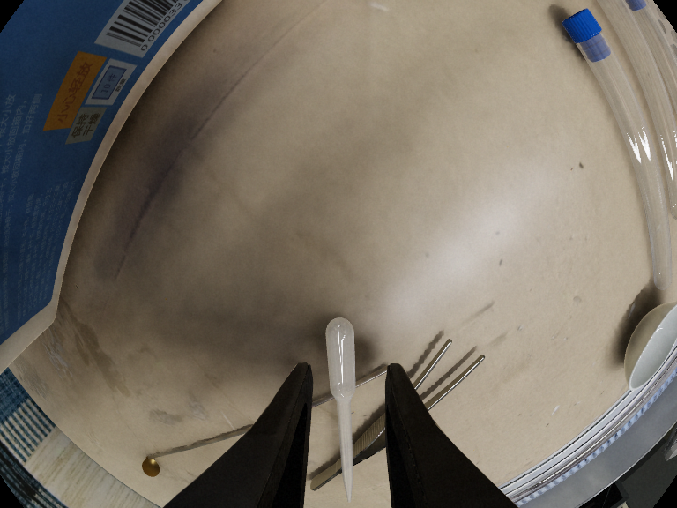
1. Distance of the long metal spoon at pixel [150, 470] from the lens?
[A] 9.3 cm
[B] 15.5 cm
B
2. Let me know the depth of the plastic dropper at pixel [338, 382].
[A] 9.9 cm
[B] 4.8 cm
A
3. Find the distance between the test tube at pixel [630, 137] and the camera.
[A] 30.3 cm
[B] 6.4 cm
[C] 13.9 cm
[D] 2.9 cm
B
